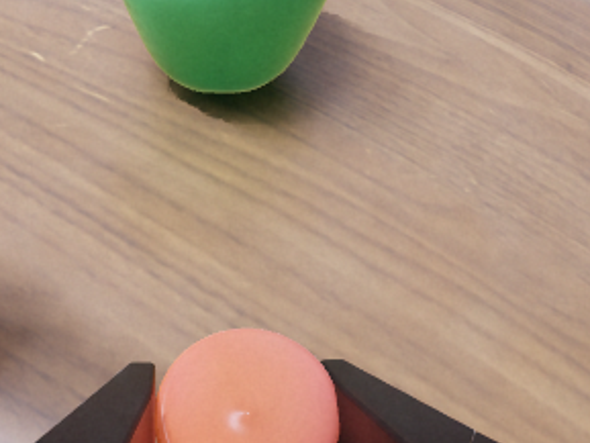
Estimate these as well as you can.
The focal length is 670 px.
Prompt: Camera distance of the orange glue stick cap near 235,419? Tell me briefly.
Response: Roughly 9.1 centimetres from the viewpoint.

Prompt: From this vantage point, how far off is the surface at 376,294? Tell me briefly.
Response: The depth is 18.3 centimetres.

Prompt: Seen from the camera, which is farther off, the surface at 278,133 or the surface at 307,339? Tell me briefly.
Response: The surface at 278,133, by depth.

